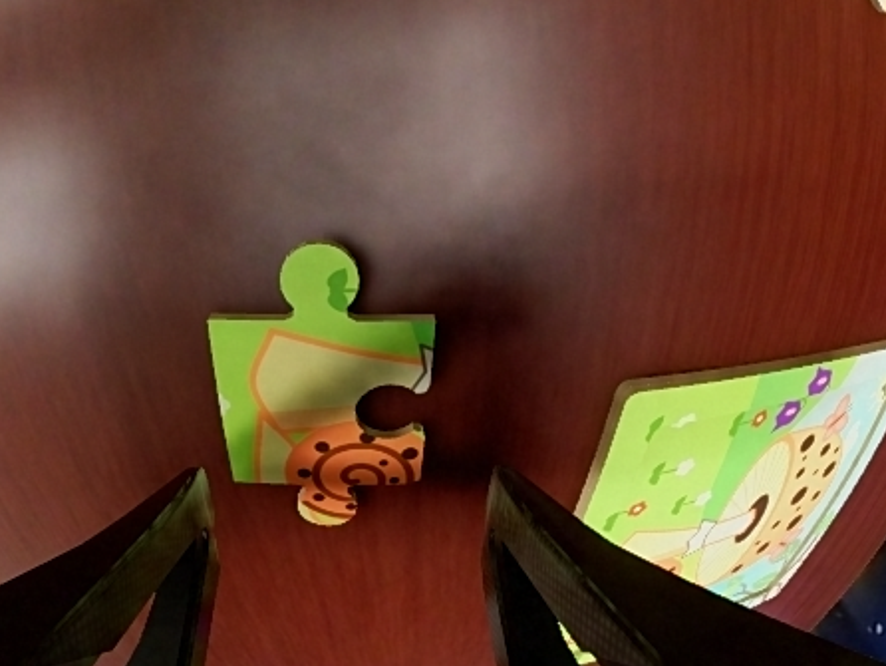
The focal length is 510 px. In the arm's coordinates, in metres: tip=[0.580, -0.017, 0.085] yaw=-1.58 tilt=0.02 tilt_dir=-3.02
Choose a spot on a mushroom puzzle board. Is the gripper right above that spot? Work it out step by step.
Mushroom puzzle board: at (726, 488)
Where the gripper would land: (345, 464)
Gap right in the picture ≈ 0.111 m
Gap up in the picture ≈ -0.028 m
Picture right, in the arm's axes = (cos(yaw), sin(yaw)) = (cos(-1.58), sin(-1.58)) = (-0.009, -1.000)
Picture up, in the arm's axes = (-sin(yaw), cos(yaw)) = (1.000, -0.009)
Move = gap right × picture right + gap up × picture up = 0.111 × (-0.009, -1.000) + (-0.028) × (1.000, -0.009) = (-0.029, -0.111) m
Target = tip + move = (0.580, -0.017) + (-0.029, -0.111) = (0.551, -0.128) m
Length of the move = √((-0.029)² + (-0.111)²) = 0.115 m
Lined up (within 0.02 m)? 0.115 ≥ 0.02, so no
